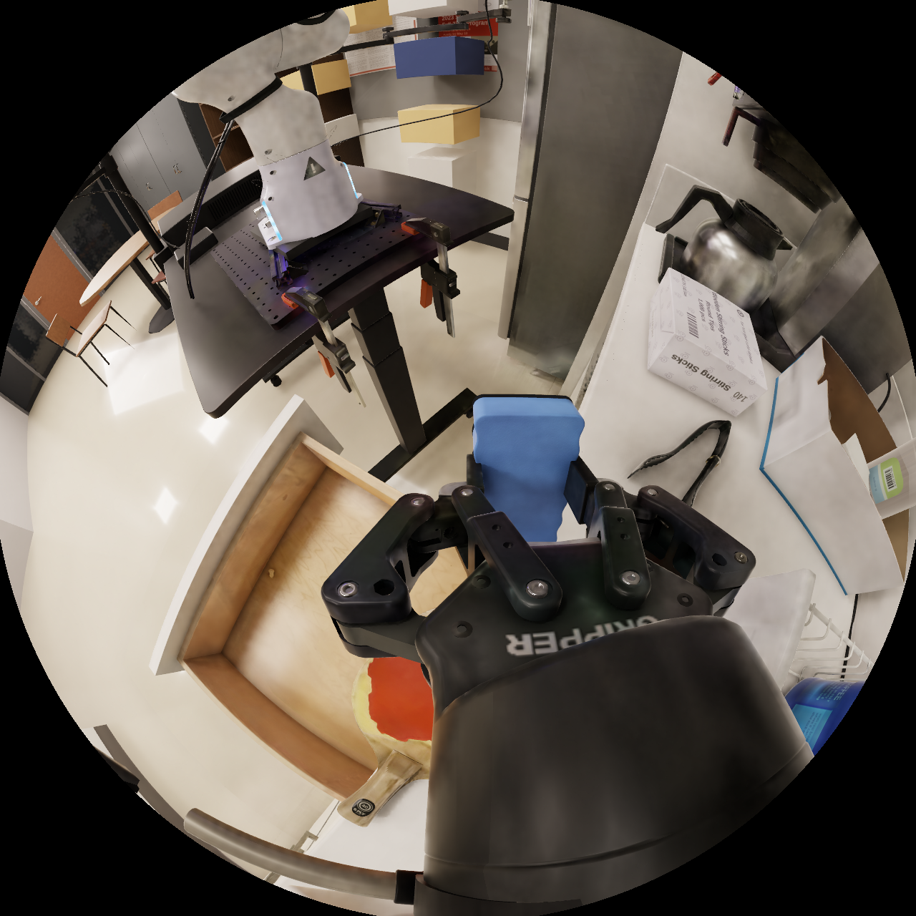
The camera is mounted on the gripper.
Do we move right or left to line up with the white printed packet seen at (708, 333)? Right!
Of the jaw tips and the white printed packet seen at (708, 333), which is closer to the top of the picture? The white printed packet seen at (708, 333)
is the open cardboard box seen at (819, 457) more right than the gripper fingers Yep
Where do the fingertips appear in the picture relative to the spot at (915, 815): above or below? Above
